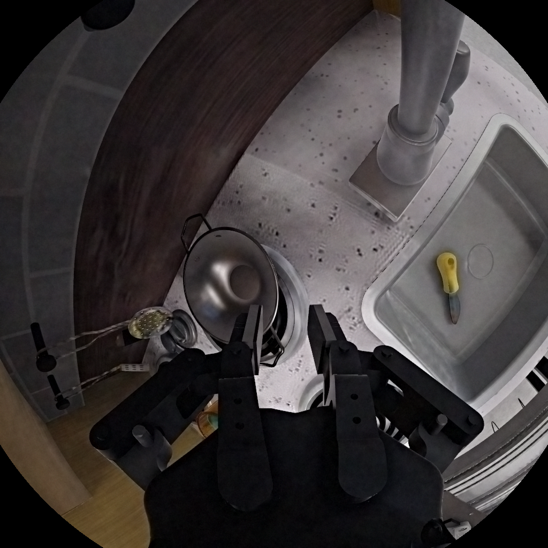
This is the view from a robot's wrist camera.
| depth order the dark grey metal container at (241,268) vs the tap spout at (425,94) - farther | The dark grey metal container |
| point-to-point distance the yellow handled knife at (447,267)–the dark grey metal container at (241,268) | 20.6 centimetres |
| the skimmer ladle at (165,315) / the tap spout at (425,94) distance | 24.2 centimetres |
